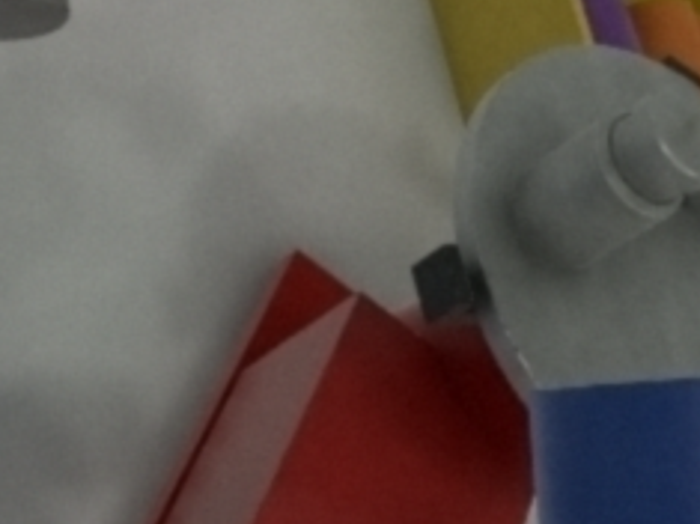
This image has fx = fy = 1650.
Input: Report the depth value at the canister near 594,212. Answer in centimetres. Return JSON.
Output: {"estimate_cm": 29.8}
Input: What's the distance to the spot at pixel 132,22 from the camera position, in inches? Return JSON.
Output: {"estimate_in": 16.8}
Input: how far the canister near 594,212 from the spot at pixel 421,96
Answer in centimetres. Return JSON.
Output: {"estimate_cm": 18.5}
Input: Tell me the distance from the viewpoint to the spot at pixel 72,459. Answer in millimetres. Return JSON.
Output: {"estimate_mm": 368}
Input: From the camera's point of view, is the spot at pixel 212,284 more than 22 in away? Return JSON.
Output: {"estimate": false}
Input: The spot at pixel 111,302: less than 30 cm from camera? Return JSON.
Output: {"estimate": false}
